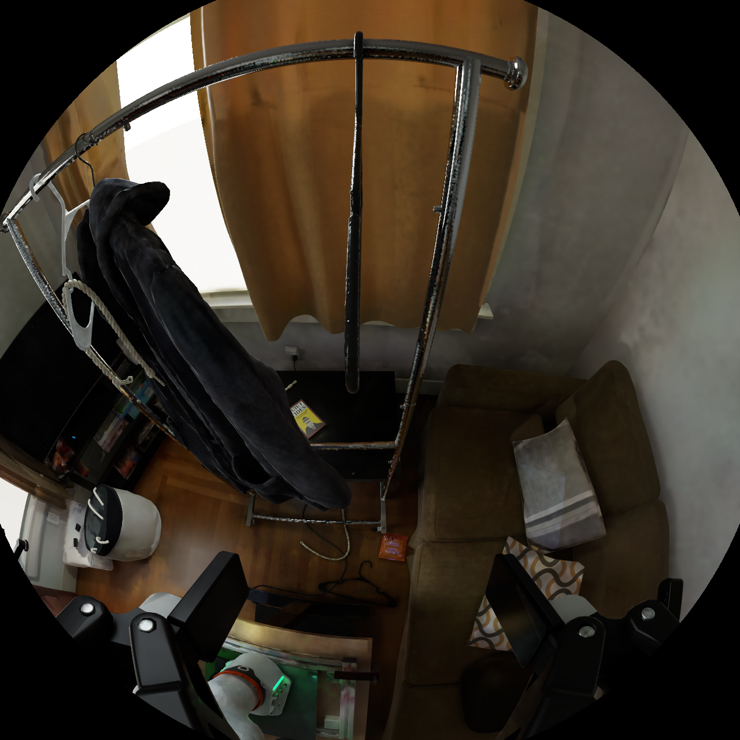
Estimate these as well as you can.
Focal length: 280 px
the white hanger at [85, 339] camera range (millimeters):
268
the striped pillow at [552, 477] camera range (millimeters):
881
point-to-point distance the white hanger at [85, 339]–the white rope at [70, 284] (millimeters):
93
distant one of the white rope at [70, 284], the spot at pixel [219, 474]:
spot at pixel [219, 474]
straight-line distance the black hanger at [350, 333] to the striped pillow at [552, 477] (millimeters):
1145
the clothes rack at [462, 126] ↔ the dark garment at [194, 376] distance (millimeters):
409
